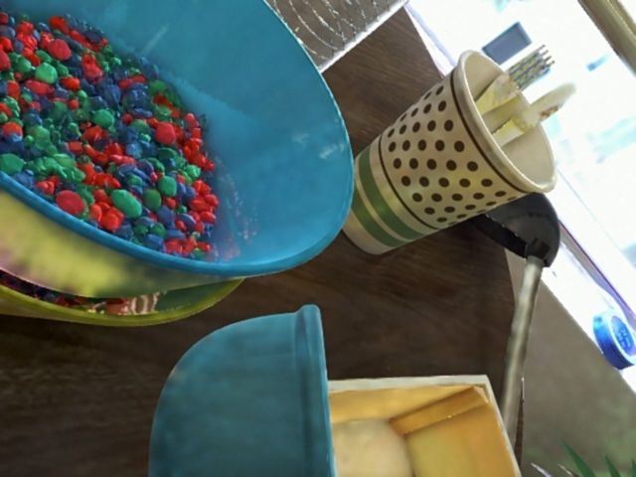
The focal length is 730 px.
[request] What's the straight distance from the patterned cup at pixel (434,173) over to the blue tape roll at pixel (607,331)? Measure in centimeters. Round it.
[reply] 87 cm
[request] Tell me how far into the scene the patterned cup at pixel (434,173) sits, measured from the camera. Measure in centimeters. Round it.
[reply] 39 cm
[request] Please tell me the depth of the surface at (339,115) as seen from the camera. Measure in centimeters. Round it.
[reply] 29 cm
[request] The surface at (275,49) is less than 20 cm from camera, true? True or false?
[reply] false
